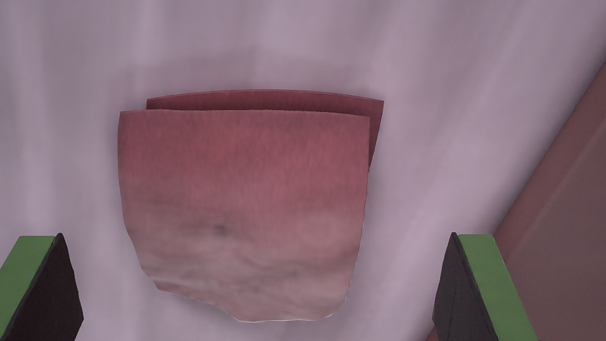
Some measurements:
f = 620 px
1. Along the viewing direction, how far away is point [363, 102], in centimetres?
12.9 cm
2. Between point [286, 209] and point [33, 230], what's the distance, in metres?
0.070 m
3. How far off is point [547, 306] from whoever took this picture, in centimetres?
16.1 cm
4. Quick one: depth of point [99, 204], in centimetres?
14.8 cm
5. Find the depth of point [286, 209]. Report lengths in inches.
5.0 in
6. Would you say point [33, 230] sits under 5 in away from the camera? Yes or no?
no
